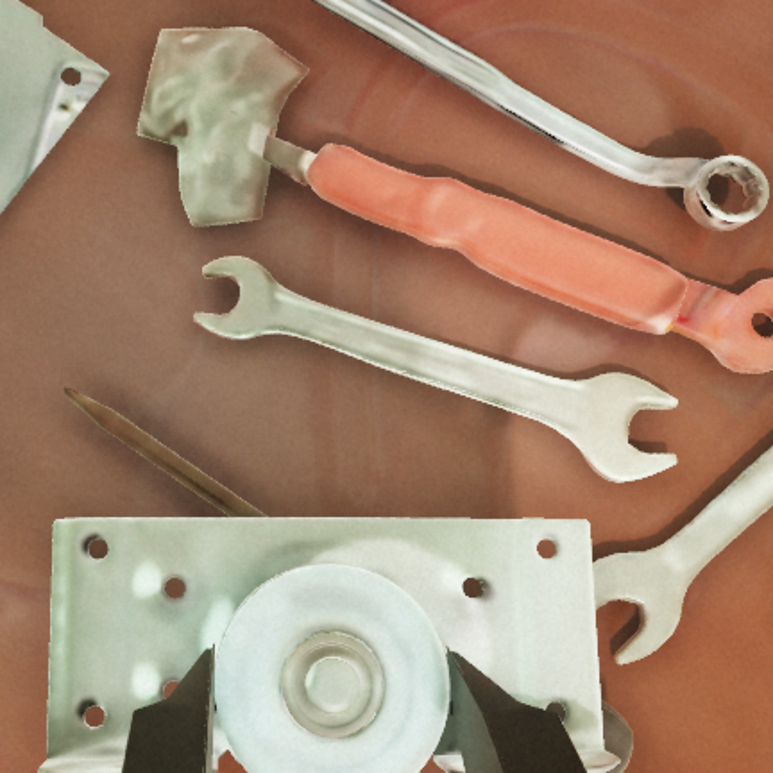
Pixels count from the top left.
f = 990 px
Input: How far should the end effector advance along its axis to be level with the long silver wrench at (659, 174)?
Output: 8.6cm
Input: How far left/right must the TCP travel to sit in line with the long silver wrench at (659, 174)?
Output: 9.2cm to the right
